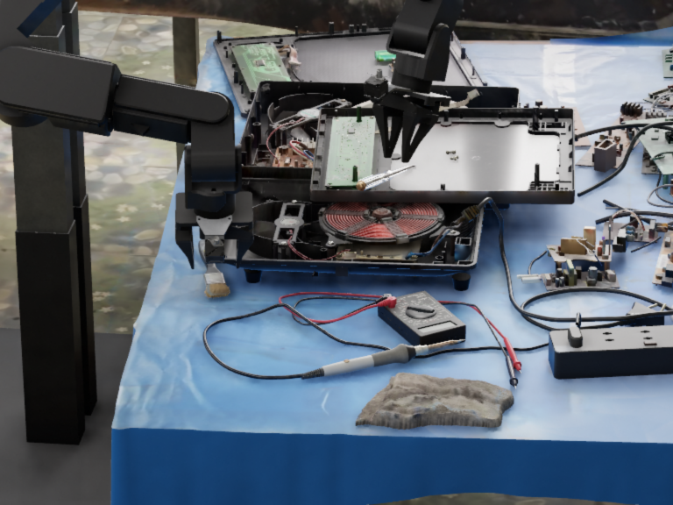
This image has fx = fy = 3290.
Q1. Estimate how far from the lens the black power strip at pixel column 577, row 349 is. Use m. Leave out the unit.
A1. 4.23

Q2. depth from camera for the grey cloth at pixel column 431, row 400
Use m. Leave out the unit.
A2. 4.14

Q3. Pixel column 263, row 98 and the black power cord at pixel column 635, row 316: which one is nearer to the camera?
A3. black power cord at pixel column 635, row 316

